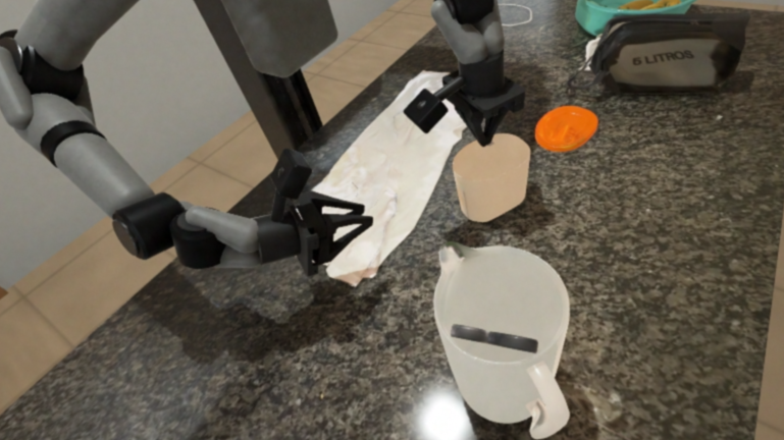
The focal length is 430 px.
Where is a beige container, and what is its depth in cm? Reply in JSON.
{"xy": [494, 178], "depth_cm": 61.4}
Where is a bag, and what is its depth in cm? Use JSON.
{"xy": [671, 58], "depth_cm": 78.1}
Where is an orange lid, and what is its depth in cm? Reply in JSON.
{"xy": [571, 125], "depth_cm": 80.7}
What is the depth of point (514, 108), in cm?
55.0
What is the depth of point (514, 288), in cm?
48.0
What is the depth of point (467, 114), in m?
0.563
